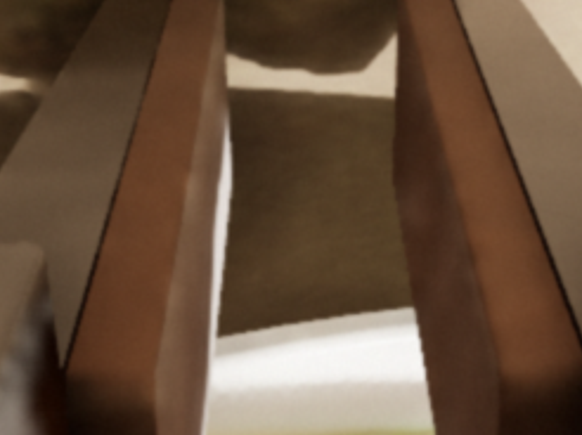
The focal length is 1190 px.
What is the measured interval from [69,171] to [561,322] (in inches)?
0.91

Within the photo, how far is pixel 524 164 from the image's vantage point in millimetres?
53

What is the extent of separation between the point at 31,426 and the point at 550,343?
0.059 ft

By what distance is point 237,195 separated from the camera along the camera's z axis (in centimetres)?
11.1

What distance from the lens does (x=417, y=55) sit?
68mm

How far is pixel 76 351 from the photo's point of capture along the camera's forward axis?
4.2 cm

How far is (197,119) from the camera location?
60 millimetres

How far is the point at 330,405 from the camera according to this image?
0.087 meters

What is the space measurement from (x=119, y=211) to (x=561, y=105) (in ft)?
0.076

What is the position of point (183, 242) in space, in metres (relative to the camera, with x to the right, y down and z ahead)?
(-0.005, 0.001, 0.051)

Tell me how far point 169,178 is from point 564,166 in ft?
0.058

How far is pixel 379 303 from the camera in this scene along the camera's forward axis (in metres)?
0.130

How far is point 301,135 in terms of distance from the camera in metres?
0.105

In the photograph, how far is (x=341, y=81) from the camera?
98 mm

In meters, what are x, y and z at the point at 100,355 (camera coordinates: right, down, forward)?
(-0.007, 0.005, 0.041)

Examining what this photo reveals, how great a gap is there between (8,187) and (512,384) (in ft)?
0.079

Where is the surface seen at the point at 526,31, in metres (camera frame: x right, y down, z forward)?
(0.014, -0.011, 0.069)
